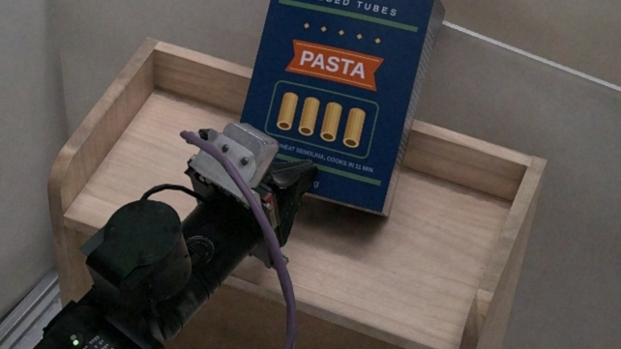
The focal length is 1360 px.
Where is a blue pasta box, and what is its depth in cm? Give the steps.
Position in the image: (330, 66)
Edges: (254, 65), (417, 106)
Size in pixels = √((417 - 254)² + (106 - 65)²) = 168 px
True size ≈ 14.7 cm
Distance = focal length · true size / size in pixels = 1360 · 14.7 / 168 = 119.0 cm
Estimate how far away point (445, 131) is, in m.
1.237
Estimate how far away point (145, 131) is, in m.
1.305
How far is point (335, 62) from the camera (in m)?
1.183
